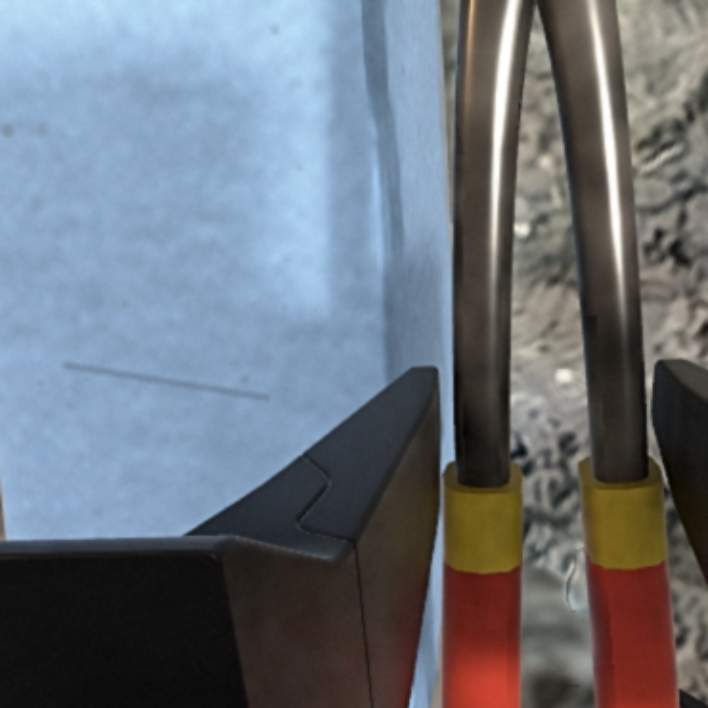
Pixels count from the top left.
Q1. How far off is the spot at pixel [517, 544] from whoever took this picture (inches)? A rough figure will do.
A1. The camera is separated from the spot at pixel [517, 544] by 4 inches.

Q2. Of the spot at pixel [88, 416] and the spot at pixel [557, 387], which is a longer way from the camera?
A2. Of the two, the spot at pixel [88, 416] and the spot at pixel [557, 387], the farther is the spot at pixel [557, 387].

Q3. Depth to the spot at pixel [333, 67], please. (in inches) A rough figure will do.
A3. Measured from the camera, the spot at pixel [333, 67] is 6 inches away.

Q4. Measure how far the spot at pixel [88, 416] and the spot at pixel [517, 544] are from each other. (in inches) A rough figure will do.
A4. The spot at pixel [88, 416] and the spot at pixel [517, 544] sit about 4 inches from each other.

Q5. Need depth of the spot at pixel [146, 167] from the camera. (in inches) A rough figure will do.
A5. In this image, the depth of the spot at pixel [146, 167] is roughly 6 inches.

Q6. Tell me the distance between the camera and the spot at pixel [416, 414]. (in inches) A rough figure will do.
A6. The z-distance from the camera to the spot at pixel [416, 414] is 3 inches.

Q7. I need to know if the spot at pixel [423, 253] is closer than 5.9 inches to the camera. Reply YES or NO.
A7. NO.

